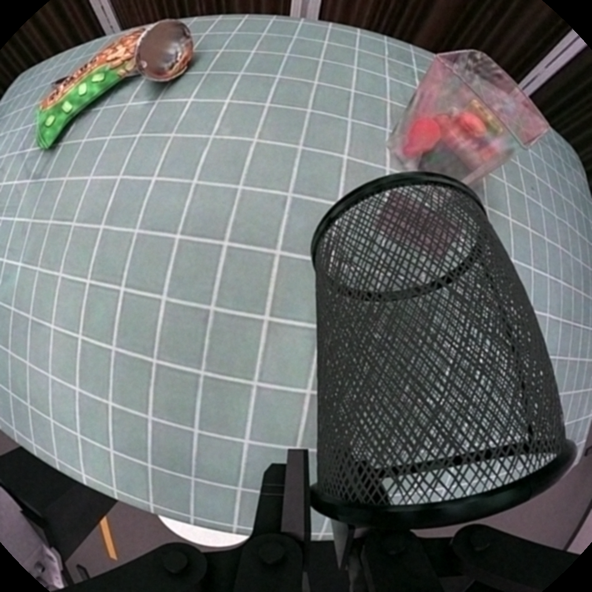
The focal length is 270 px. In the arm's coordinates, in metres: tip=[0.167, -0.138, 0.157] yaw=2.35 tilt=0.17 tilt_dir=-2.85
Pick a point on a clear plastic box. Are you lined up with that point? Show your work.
Clear plastic box: pixel (478, 116)
Where the gripper would land: (294, 393)
Gap right in the image ~ 0.108 m
Gap up in the image ~ 0.173 m
Image right, in the arm's axes = (cos(yaw), sin(yaw)) = (cos(2.35), sin(2.35)) = (-0.703, 0.711)
Image up, in the arm's axes = (-sin(yaw), cos(yaw)) = (-0.711, -0.703)
Move = gap right * image right + gap up * image up = 0.108 * (-0.703, 0.711) + 0.173 * (-0.711, -0.703) = (-0.199, -0.045) m
Target = tip + move = (0.167, -0.138) + (-0.199, -0.045) = (-0.032, -0.183) m
Distance to move = sqrt((-0.199)**2 + (-0.045)**2) = 0.204 m
Lined up (within 0.02 m)? 0.204 >= 0.02, so no
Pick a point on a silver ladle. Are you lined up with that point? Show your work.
Silver ladle: pixel (162, 41)
Where the gripper would land: (294, 393)
Gap right in the image ~ -0.144 m
Gap up in the image ~ 0.339 m
Image right, in the arm's axes = (cos(yaw), sin(yaw)) = (cos(2.35), sin(2.35)) = (-0.703, 0.711)
Image up, in the arm's axes = (-sin(yaw), cos(yaw)) = (-0.711, -0.703)
Move = gap right * image right + gap up * image up = -0.144 * (-0.703, 0.711) + 0.339 * (-0.711, -0.703) = (-0.140, -0.341) m
Target = tip + move = (0.167, -0.138) + (-0.140, -0.341) = (0.027, -0.479) m
Distance to move = sqrt((-0.140)**2 + (-0.341)**2) = 0.369 m
Lined up (within 0.02 m)? 0.369 >= 0.02, so no
